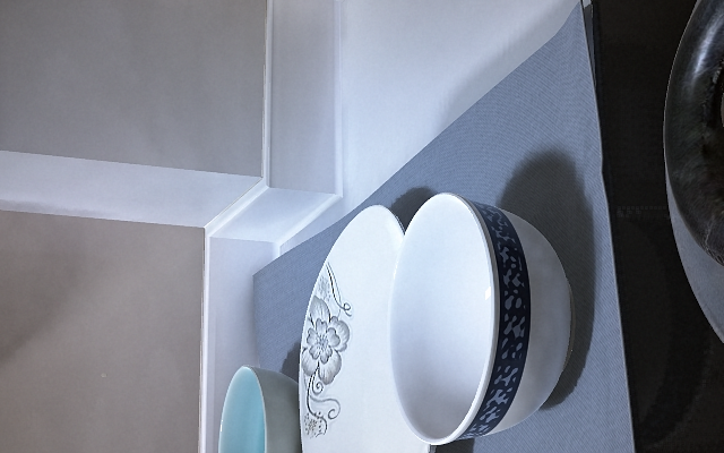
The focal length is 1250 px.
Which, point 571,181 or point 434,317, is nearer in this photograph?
point 571,181

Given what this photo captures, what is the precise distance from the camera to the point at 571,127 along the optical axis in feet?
1.985

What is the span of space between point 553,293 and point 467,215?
0.243 feet

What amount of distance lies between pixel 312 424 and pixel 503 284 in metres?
0.331

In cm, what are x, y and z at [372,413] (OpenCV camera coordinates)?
(0.7, 12.0, 80.0)

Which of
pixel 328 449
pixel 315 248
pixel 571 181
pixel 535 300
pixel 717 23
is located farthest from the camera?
pixel 315 248

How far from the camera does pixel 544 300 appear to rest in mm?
556

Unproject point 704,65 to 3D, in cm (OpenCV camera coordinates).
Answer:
(12.3, -5.8, 44.9)

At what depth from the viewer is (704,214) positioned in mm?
435

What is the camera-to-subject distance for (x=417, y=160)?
781 mm

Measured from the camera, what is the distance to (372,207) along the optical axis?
0.760 meters

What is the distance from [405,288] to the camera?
64.8cm

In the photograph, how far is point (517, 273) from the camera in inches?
21.75

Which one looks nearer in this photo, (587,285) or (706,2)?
(706,2)

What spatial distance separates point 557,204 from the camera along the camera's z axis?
0.613 metres

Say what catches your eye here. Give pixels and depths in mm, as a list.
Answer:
- white bowl (482, 347): 644 mm

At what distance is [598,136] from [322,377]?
1.106 ft

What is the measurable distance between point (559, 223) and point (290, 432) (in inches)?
12.23
